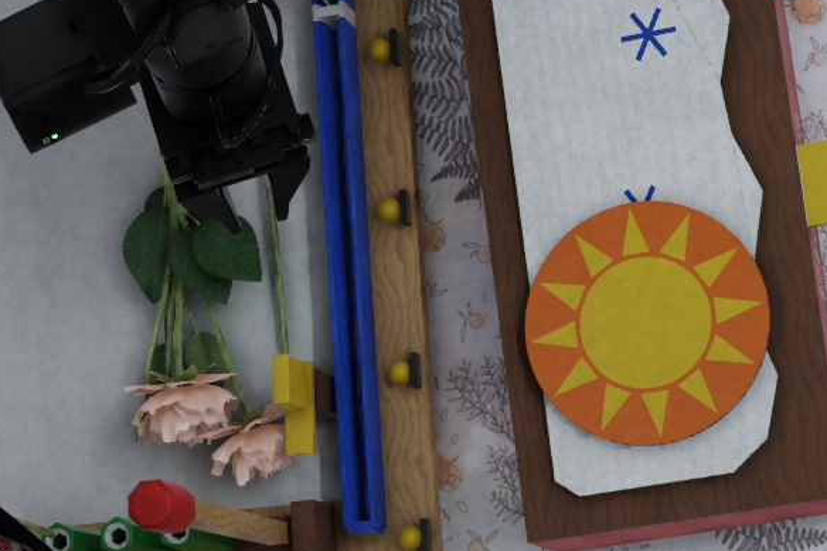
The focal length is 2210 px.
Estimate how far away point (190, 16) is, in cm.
98.8
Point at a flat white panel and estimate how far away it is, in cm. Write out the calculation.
Location: (588, 30)
Edges: (508, 129), (724, 101)
Span in pixels = √((724 − 508)² + (129 − 101)²) = 218 px
Physical span ≈ 11.7 cm
Distance = focal length × physical span ÷ span in pixels = 2210 × 11.7 ÷ 218 = 118.6 cm
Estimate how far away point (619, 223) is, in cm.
117.1
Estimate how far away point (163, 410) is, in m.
1.262
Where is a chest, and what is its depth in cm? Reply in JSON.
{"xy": [792, 184], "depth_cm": 116.1}
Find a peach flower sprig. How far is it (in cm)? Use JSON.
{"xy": [210, 259], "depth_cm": 127.9}
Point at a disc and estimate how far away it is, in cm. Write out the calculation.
Location: (667, 291)
Edges: (525, 323), (770, 323)
Span in pixels = 770 − 525 = 245 px
Physical span ≈ 13.0 cm
Distance = focal length × physical span ÷ span in pixels = 2210 × 13.0 ÷ 245 = 117.3 cm
